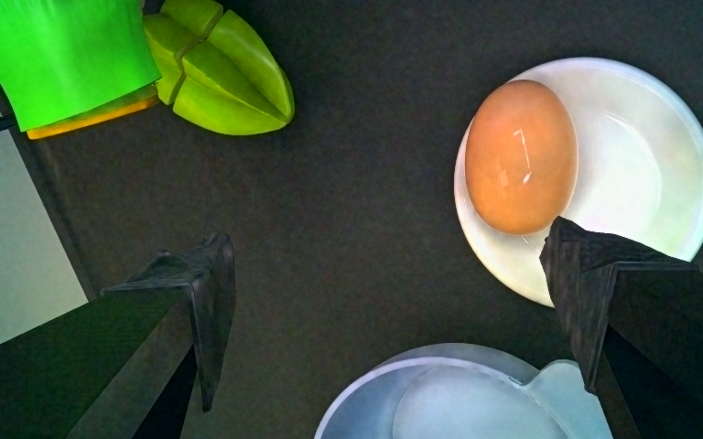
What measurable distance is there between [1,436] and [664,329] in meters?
0.079

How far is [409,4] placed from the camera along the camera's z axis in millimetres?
352

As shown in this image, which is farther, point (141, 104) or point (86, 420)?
point (141, 104)

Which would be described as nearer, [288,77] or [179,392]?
[179,392]

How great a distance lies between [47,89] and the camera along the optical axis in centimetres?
13.9

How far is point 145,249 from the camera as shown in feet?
1.409

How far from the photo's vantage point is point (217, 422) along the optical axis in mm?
432

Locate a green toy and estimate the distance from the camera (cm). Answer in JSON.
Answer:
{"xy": [215, 98], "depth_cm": 36.1}

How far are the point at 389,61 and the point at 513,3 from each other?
0.188 ft

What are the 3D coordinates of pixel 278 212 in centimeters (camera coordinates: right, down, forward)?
(-3.4, -0.3, 39.5)

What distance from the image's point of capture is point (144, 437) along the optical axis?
118 mm

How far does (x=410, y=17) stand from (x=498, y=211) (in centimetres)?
9.7

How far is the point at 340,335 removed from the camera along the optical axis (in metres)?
0.395

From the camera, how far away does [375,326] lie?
0.386 metres

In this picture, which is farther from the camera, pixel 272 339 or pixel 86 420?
pixel 272 339

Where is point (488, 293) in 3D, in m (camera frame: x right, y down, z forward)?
(0.059, 0.032, 0.362)

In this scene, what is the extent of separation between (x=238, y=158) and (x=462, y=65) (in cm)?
11.7

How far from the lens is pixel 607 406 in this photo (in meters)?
0.130
